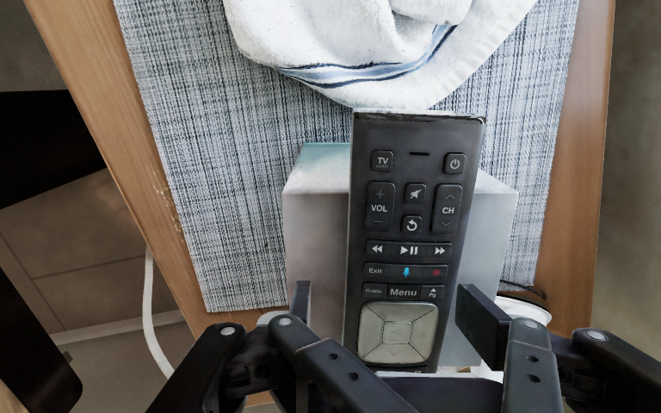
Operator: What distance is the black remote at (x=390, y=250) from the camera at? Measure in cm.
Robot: about 12.9 cm
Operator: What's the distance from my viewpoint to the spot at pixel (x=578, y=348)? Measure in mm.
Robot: about 107 mm
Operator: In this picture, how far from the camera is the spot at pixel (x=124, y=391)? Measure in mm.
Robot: about 824 mm
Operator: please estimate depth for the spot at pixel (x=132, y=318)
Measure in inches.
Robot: about 43.4 in
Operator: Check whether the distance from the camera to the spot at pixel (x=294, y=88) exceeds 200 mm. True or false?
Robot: true
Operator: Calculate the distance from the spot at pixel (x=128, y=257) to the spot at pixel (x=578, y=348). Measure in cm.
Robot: about 116.7 cm
